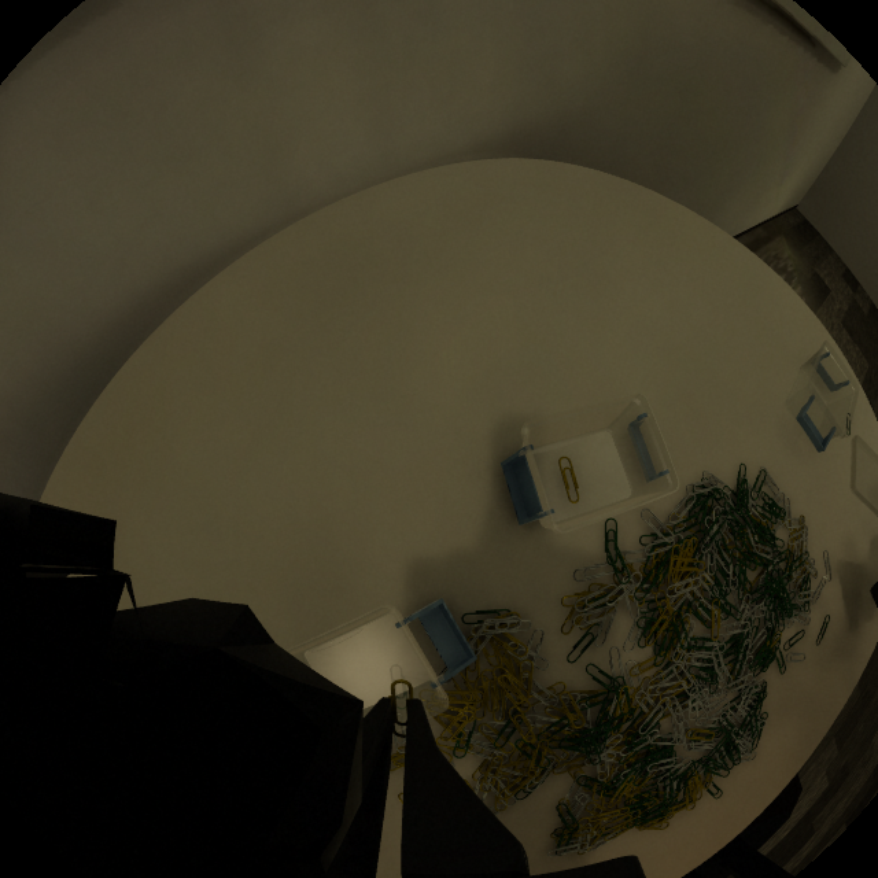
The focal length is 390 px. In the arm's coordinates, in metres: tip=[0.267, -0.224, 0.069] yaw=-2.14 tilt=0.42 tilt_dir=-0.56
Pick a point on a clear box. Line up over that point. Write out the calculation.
Clear box: pixel (611, 454)
Where the gripper would land: (417, 651)
Error right in the image ≈ 0.121 m
Error up in the image ≈ 0.114 m
Image right, in the arm's axes = (cos(yaw), sin(yaw)) = (cos(-2.14), sin(-2.14)) = (-0.539, -0.842)
Image up, in the arm's axes = (-sin(yaw), cos(yaw)) = (0.842, -0.539)
Move = error right * image right + error up * image up = 0.121 * (-0.539, -0.842) + 0.114 * (0.842, -0.539) = (0.031, -0.163) m
New position = tip + move = (0.267, -0.224) + (0.031, -0.163) = (0.298, -0.387) m
Distance to move = sqrt(0.031^2 + (-0.163)^2) = 0.166 m
Lined up already (within 0.02 m)? 0.166 >= 0.02, so no
